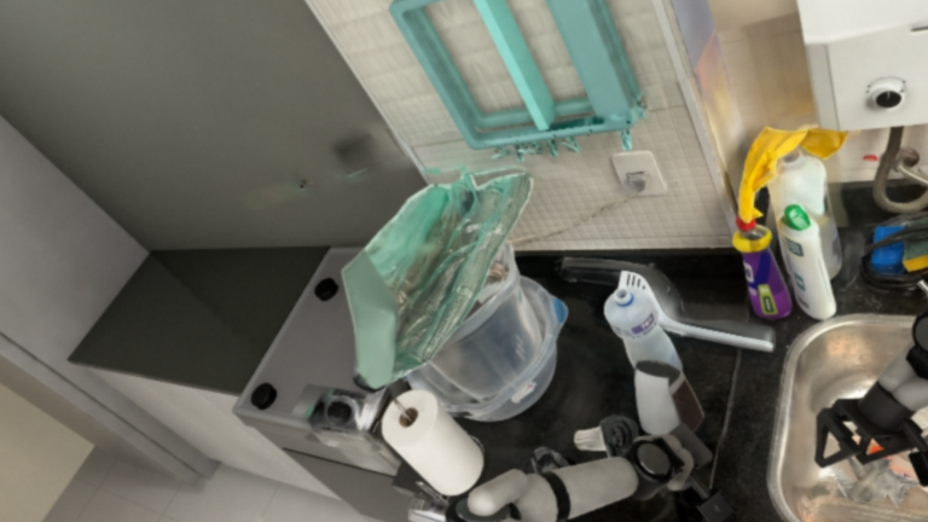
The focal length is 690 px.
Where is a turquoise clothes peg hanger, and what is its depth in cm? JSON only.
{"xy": [593, 65], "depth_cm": 109.6}
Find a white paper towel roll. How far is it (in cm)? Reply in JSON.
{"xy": [454, 453], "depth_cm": 134.7}
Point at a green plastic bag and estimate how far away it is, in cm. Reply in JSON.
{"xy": [405, 328], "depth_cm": 124.1}
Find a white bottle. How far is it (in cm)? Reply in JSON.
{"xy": [816, 282], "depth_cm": 122.9}
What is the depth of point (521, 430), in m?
1.441
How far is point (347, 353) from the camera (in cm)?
187.5
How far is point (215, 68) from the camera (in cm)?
182.0
